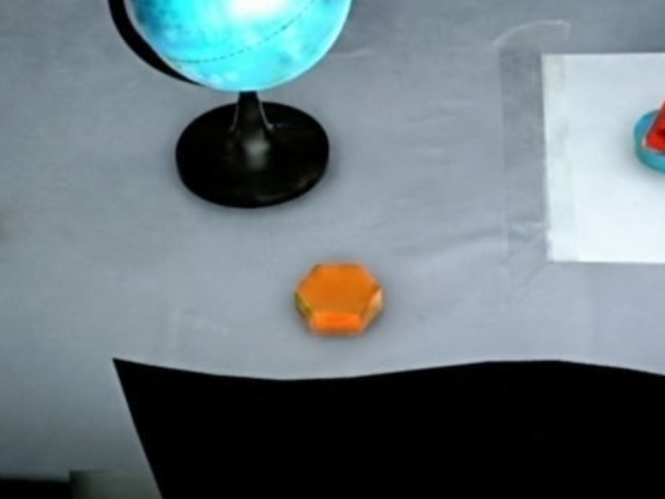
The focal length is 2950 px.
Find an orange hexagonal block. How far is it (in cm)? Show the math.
Position in the image: (347, 291)
Endpoints: (295, 298), (380, 298)
Span in the image = 380 − 295 = 85 px
Physical span ≈ 5.1 cm
Distance from the camera = focal length × physical span ÷ span in the image = 2950 × 5.1 ÷ 85 = 177.0 cm
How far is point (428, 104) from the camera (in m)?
1.961
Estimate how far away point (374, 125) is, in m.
1.947
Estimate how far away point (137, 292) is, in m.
1.832
